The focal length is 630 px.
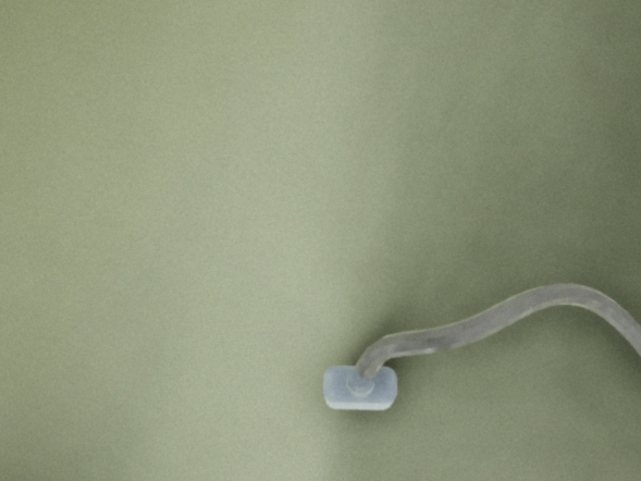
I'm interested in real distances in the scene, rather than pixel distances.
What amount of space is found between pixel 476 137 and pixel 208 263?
0.078 metres

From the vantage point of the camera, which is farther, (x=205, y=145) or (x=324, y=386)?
(x=205, y=145)

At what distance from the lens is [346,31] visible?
181 mm

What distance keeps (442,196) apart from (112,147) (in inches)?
3.55

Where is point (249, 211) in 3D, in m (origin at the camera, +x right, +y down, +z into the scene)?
(-0.019, -0.008, 0.166)

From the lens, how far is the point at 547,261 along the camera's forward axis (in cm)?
15.8

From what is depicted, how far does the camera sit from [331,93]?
0.574 feet

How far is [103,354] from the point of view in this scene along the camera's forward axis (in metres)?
0.156

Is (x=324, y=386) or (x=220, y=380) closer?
(x=324, y=386)

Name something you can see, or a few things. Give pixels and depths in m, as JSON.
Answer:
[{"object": "usb plug", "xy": [344, 386], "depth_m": 0.123}, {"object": "charging cable", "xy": [403, 344], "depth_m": 0.109}]

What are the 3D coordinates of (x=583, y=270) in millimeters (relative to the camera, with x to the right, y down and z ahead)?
(65, 7, 157)

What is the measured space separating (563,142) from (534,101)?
0.014 meters

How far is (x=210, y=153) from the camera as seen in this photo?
0.171 meters

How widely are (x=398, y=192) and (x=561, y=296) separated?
0.058m

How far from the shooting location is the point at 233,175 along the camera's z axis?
16.9 centimetres

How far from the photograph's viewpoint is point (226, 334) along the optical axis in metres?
0.156

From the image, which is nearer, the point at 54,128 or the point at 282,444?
the point at 282,444

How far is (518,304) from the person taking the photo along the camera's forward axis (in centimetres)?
11.1
